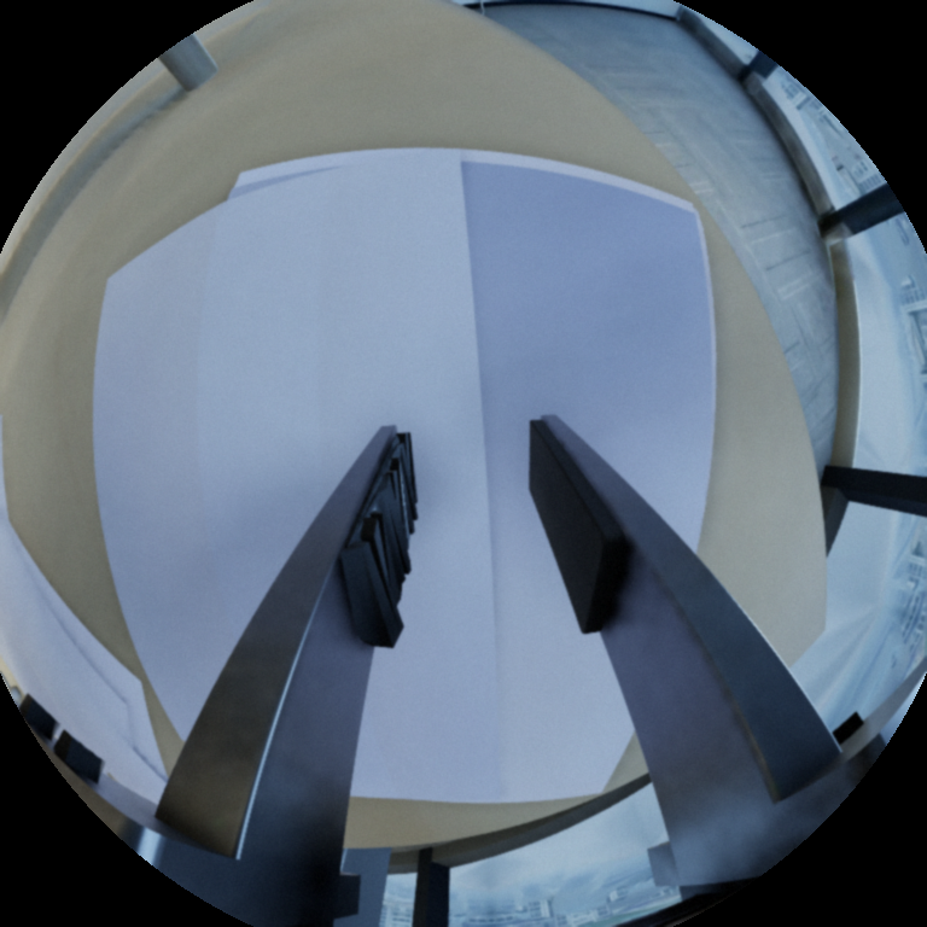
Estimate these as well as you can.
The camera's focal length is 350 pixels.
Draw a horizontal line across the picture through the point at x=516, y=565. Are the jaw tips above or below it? above
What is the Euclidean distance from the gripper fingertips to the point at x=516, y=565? 45 millimetres
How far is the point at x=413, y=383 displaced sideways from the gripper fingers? left: 17 millimetres
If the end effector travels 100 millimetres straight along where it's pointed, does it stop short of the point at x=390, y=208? no
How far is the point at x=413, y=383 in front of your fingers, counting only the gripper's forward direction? 28 millimetres
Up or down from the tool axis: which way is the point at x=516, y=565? down
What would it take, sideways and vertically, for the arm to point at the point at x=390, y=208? left: 27 millimetres and up: 76 millimetres
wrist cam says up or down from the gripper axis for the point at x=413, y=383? up
